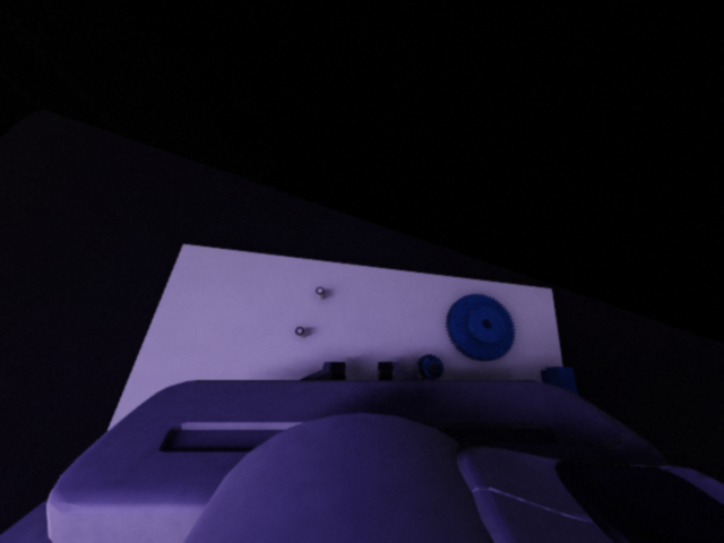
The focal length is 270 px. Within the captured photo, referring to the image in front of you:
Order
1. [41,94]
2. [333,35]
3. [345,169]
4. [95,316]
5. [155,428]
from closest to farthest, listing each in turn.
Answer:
[155,428]
[95,316]
[333,35]
[345,169]
[41,94]

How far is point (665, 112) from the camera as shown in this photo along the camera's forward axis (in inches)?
16.62

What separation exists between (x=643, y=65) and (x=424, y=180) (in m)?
0.409

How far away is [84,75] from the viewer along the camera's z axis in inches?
33.09

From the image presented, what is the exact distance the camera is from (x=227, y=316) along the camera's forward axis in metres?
0.258

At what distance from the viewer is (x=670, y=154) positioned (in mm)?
469

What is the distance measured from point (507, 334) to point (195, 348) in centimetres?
28.5

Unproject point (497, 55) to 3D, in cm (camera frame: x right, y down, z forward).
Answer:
(21.3, -33.9, 42.7)

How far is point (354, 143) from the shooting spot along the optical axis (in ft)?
2.218

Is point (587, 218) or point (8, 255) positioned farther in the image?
point (587, 218)

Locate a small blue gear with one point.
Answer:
[438,369]

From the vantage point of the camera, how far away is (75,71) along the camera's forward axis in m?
0.840

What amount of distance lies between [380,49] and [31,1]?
0.907 metres

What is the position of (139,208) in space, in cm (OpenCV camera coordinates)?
(-25.2, -7.1, 30.7)

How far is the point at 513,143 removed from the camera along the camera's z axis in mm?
548

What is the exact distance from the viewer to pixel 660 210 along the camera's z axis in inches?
22.28

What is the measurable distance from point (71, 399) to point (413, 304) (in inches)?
12.38

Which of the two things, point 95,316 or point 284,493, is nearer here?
point 284,493

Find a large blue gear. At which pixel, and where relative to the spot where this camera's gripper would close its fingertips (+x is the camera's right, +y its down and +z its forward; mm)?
(475, 338), offset (101, -12, 46)
